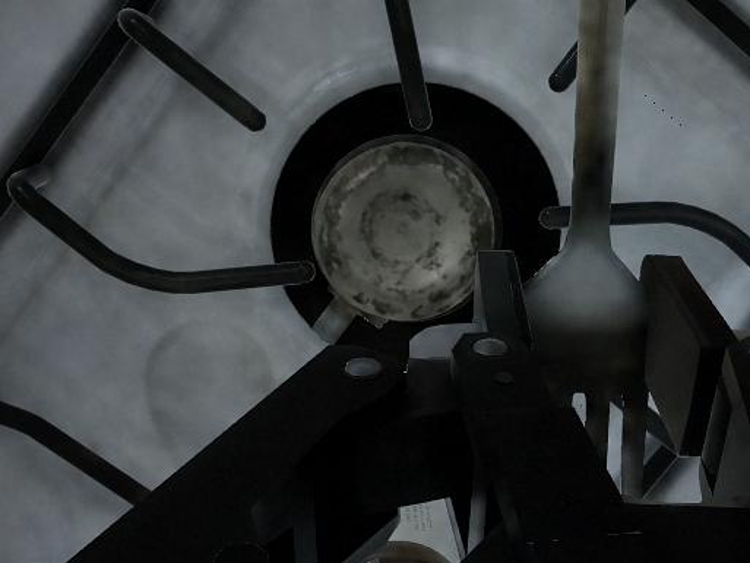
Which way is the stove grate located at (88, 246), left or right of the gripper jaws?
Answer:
left
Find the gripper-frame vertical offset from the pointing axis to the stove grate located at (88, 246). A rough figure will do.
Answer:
down 2 centimeters
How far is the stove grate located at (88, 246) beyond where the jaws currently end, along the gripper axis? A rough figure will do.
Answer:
8 centimeters
